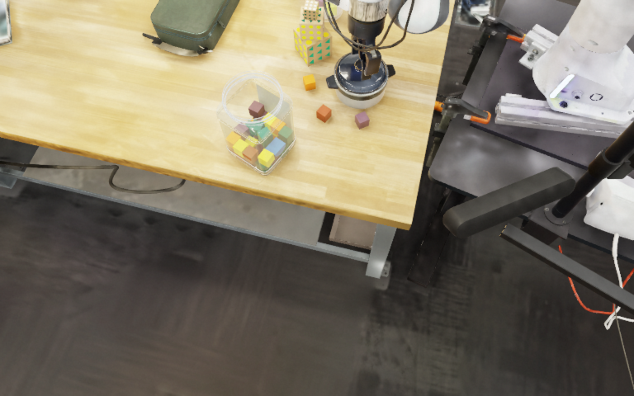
farther from camera (point <573, 350> vs the wooden puzzle cube at <310, 27>): Point <573, 350>
depth reading for point <115, 70>: 4.1ft
the clear jar at <248, 133> distance from lens: 3.1ft
closer to camera (the grey container at <331, 81> vs point <18, 205>): The grey container at <331, 81>
depth to the large wooden cube at <312, 57>: 3.9ft
distance camera to point <347, 104>: 3.8ft
